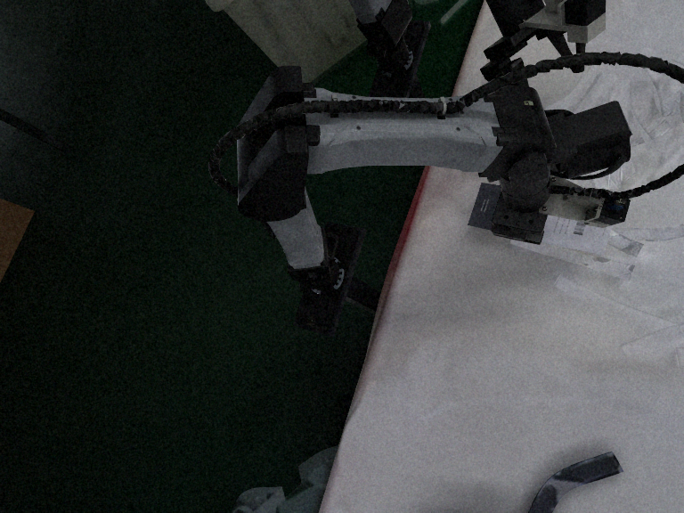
The image puts the point at (602, 150) at a depth of 42.4 centimetres.
The image puts the point at (467, 103) at a depth of 36.4 centimetres.
The image puts the point at (564, 223) at a depth of 60.2 centimetres.
The image puts the point at (549, 174) at a depth of 46.9 centimetres.
The image puts the point at (290, 137) at a depth of 33.4 centimetres.
The image puts the point at (568, 38) at a depth of 48.6 centimetres.
